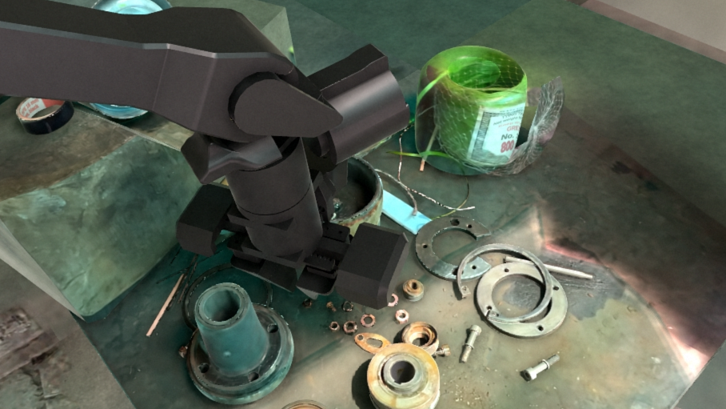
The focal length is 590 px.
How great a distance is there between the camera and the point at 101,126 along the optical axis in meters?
0.532

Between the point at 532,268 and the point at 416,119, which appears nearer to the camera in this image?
the point at 532,268

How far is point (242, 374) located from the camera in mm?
495

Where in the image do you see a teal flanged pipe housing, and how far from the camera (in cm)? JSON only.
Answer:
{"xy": [230, 350], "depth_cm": 47.0}

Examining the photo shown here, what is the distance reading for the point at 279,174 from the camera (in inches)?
14.87

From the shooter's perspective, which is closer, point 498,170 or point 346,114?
point 346,114

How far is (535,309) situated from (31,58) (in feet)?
1.449

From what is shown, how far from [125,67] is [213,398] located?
0.303m

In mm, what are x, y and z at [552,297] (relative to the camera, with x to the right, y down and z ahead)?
(175, 86, 550)

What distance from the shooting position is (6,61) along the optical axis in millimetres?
256

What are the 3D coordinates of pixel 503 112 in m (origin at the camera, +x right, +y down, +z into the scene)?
(0.142, -0.093, 0.605)

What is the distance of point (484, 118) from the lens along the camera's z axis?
0.604 m

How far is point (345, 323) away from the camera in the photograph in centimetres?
53.9

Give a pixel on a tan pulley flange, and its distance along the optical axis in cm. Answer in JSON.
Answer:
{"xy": [398, 392], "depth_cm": 46.4}

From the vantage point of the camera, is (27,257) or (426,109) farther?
(426,109)

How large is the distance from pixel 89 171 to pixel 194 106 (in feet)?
0.759

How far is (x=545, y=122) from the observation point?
2.116 ft

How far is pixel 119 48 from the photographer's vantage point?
28.0cm

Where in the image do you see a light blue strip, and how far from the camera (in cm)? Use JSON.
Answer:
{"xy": [392, 212], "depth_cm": 63.4}

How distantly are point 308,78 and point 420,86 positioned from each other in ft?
0.871

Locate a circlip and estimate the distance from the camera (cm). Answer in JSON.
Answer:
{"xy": [517, 250], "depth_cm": 58.5}
